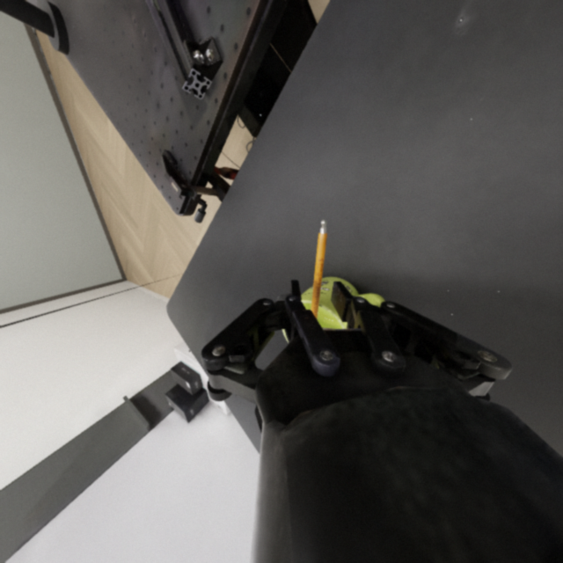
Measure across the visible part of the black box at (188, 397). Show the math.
Physical size ≈ 21.6 cm
Edges: (175, 385), (200, 409)
Size in the image = sqrt((200 - 175)^2 + (409 - 385)^2) = 35 px
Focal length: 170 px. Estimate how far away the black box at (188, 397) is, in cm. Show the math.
Depth = focal length * physical size / size in the image = 170 * 21.6 / 35 = 104.9 cm
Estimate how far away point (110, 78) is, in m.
0.35
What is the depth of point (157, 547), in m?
0.62
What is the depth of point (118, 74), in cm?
33.5
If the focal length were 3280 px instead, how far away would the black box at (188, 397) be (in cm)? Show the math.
Depth = focal length * physical size / size in the image = 3280 * 21.6 / 35 = 2024.2 cm
